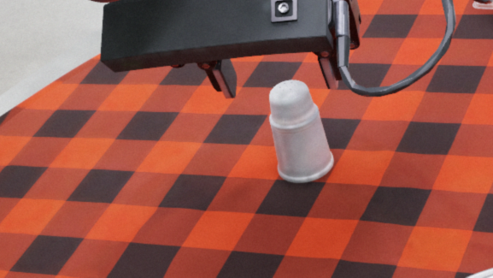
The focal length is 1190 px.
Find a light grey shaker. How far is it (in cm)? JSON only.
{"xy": [297, 115], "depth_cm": 85.9}
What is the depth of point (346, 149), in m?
0.908
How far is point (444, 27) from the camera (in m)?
1.030
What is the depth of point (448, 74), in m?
0.966
